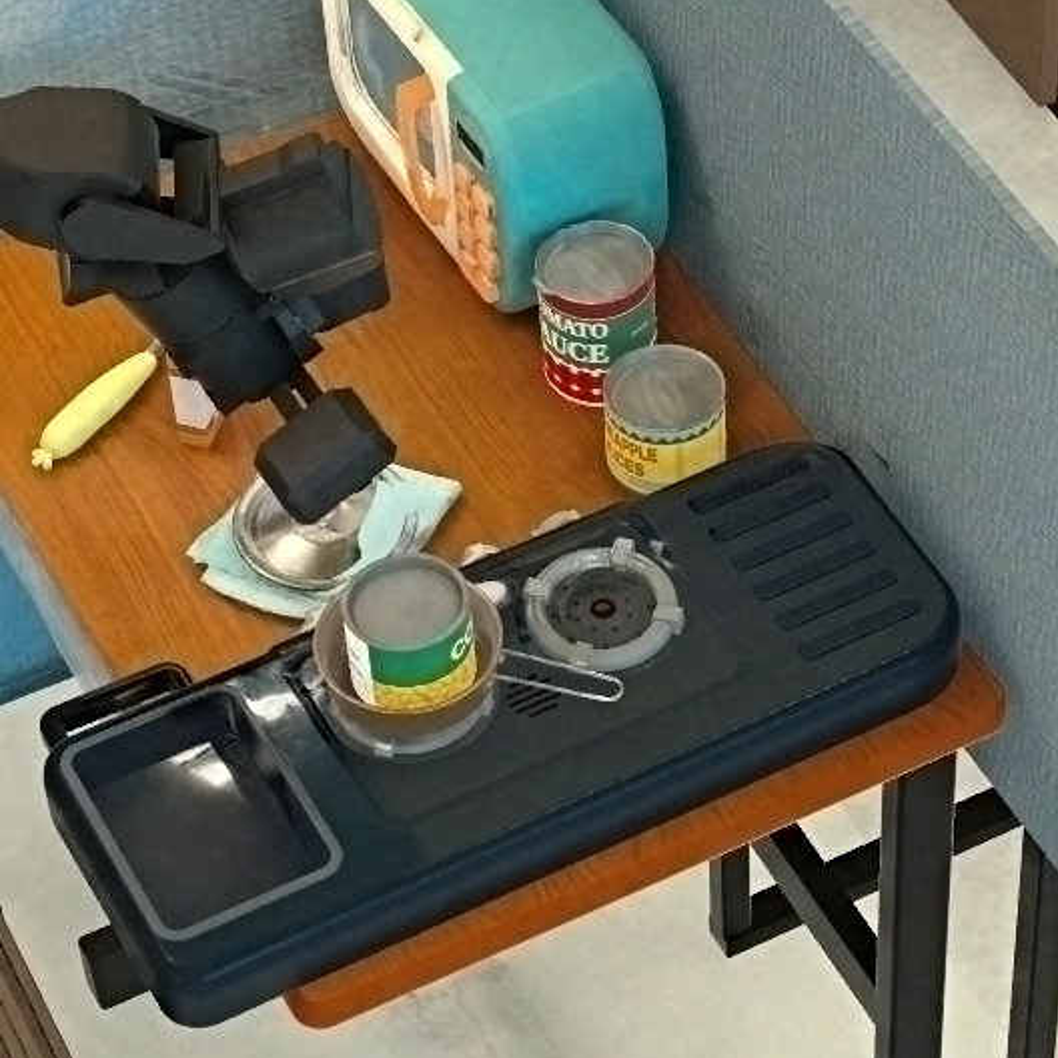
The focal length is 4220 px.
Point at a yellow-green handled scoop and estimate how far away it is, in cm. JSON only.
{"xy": [121, 385], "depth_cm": 235.7}
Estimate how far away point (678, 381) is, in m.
2.315
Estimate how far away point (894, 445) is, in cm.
227.5
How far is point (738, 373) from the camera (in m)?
2.384
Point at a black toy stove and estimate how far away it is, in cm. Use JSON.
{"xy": [285, 876], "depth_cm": 215.0}
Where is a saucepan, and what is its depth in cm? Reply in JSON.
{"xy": [437, 716], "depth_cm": 213.9}
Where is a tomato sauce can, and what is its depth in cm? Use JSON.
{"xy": [582, 323], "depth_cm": 231.8}
